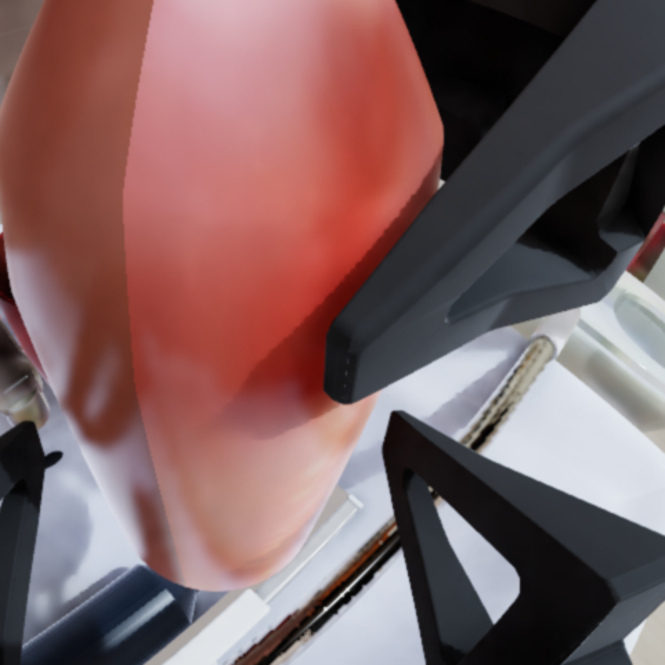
Query: farther from camera: point (625, 172) or point (610, 451)?
Result: point (610, 451)
Query: I'd like the distance from the camera to point (7, 461). (Unit: inches) Just the number.
Result: 3.2
Query: Tell me the distance between the camera and point (617, 407). (Unit: inches) Just the number.
Result: 40.8
Query: Pick the nearer of point (577, 483) and point (422, 501).
Result: point (422, 501)
Query: How far into the scene is point (266, 22), counting from the camera? (Unit: inches) Just the number.
Result: 1.4
